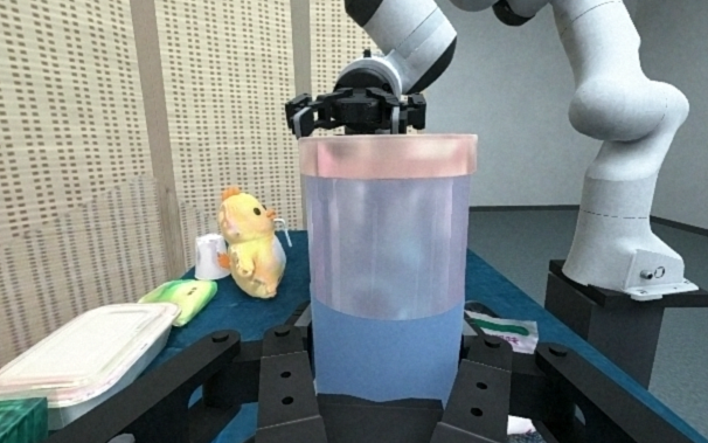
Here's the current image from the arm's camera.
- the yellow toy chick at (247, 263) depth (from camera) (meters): 0.568
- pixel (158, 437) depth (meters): 0.081
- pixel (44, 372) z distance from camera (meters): 0.357
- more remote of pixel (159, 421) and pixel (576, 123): pixel (576, 123)
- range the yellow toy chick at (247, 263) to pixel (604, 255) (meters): 0.656
